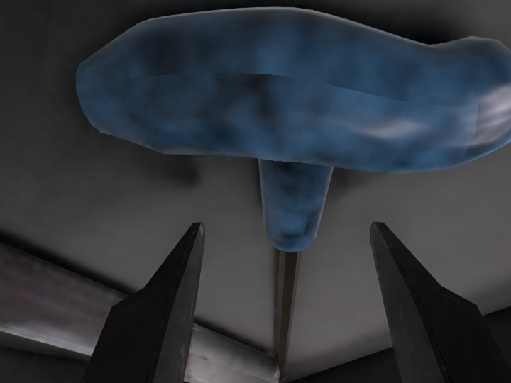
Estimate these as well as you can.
Input: left or right to line up w/ the surface at (465, 232)?
Output: right
Input: how much further does the gripper need to advance to be level with the surface at (465, 232)
In centimetres, please.
Output: 2.0 cm
Input: Does the surface at (326, 207) lie left or right of the jaws?
Output: right
Input: How far does the hand have to reach forward to get level with the surface at (326, 207) in centimetres?
Output: 1.8 cm
Input: Compute the distance along the gripper's forward axis from the finger tips to the surface at (412, 5). In centimetres, please.
Output: 0.7 cm
